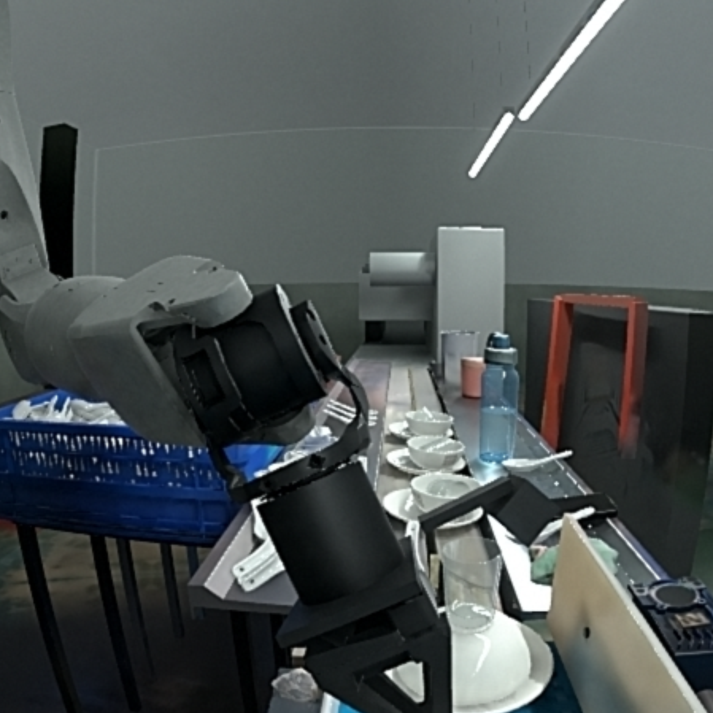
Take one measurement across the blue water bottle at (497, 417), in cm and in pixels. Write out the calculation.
True size ≈ 19.0 cm
Endpoints: (496, 463), (500, 365)
Size in pixels = √((500 − 496)² + (463 − 365)²) = 98 px
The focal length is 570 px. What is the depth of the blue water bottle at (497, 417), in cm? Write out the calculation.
Distance = focal length × true size / size in pixels = 570 × 19.0 / 98 = 110.5 cm
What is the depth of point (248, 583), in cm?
59.1
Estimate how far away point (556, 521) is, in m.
0.733
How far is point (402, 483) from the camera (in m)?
1.040
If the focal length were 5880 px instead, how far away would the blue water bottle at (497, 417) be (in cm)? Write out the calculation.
Distance = focal length × true size / size in pixels = 5880 × 19.0 / 98 = 1140.0 cm
